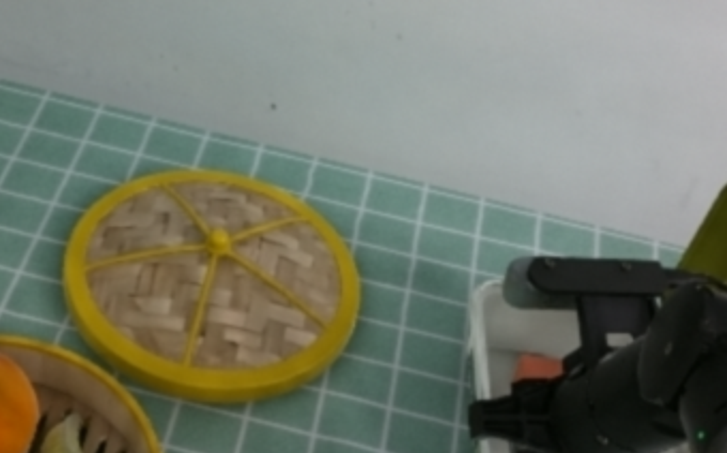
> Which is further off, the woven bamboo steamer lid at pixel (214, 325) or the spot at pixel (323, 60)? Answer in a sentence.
The farther one is the spot at pixel (323, 60).
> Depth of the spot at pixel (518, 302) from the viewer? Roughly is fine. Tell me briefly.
Depth: 28 inches.
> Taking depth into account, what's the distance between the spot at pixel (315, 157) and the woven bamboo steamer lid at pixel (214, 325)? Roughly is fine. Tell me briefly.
9 inches or so.
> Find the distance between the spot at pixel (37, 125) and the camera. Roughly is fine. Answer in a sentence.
The spot at pixel (37, 125) sits about 39 inches away.
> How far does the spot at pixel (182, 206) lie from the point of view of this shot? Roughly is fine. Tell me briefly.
Roughly 35 inches.
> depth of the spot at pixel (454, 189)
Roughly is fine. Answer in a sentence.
Its depth is about 41 inches.
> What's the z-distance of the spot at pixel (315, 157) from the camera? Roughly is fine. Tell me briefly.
Estimated at 40 inches.
